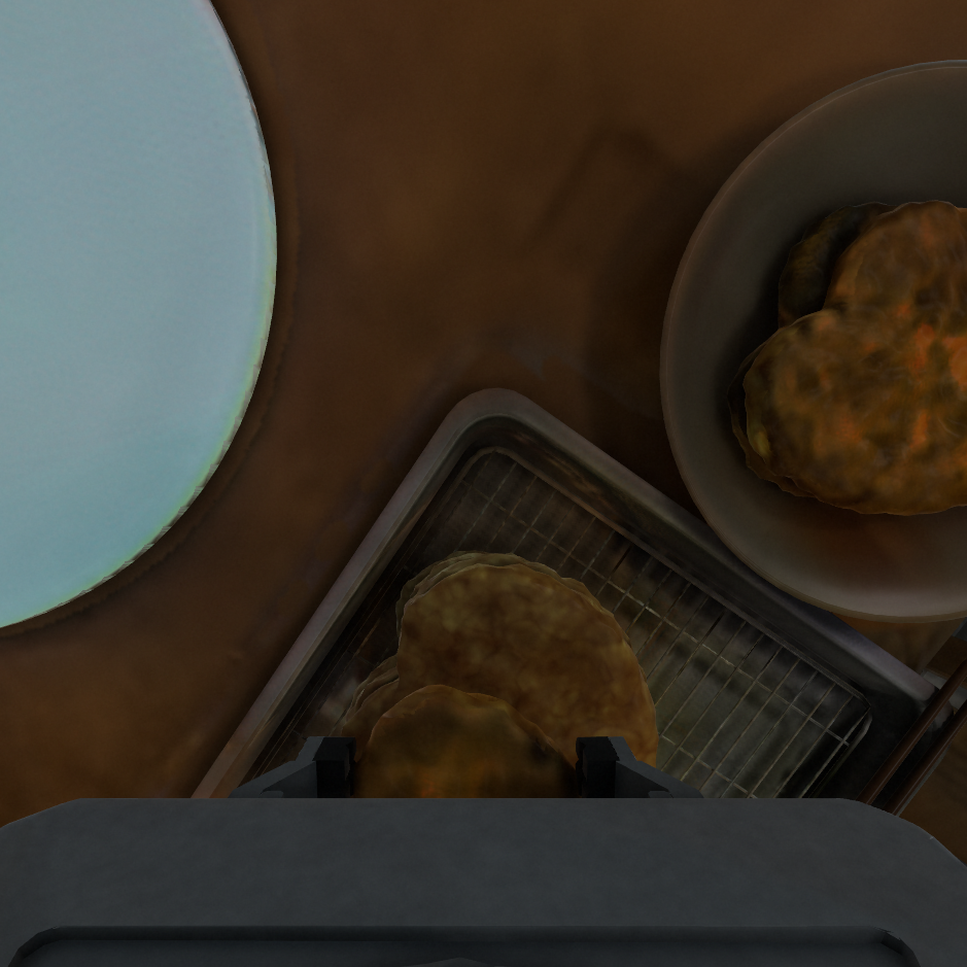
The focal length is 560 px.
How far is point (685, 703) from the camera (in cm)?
29.1
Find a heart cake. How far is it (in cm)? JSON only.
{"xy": [901, 327], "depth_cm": 22.3}
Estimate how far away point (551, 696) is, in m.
0.223
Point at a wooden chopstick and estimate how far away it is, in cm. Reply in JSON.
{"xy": [869, 797], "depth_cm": 26.9}
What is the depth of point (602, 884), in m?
0.105
